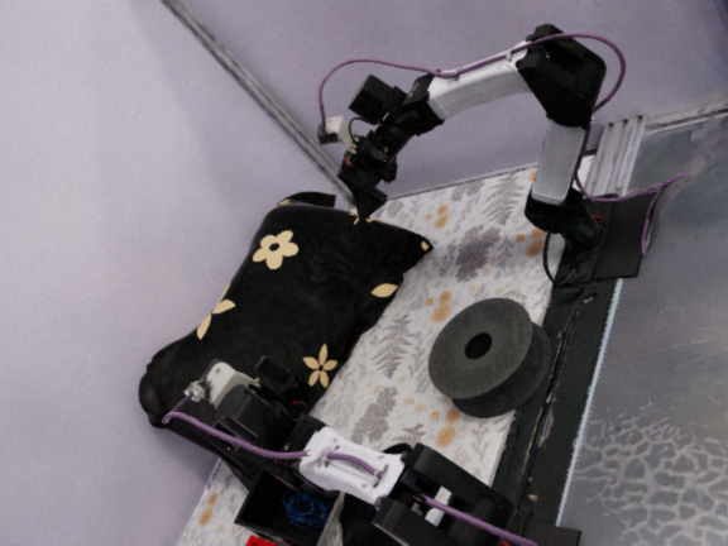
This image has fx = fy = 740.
Would the dark grey round spool at [497, 354] be more than 3 metres from the camera in this shot? (yes/no)
no
Would pixel [67, 334] be more than 2 metres from the camera in this shot? (yes/no)
no
Would pixel [705, 58] be more than 0.9 metres from the camera in this shot? (yes/no)
yes
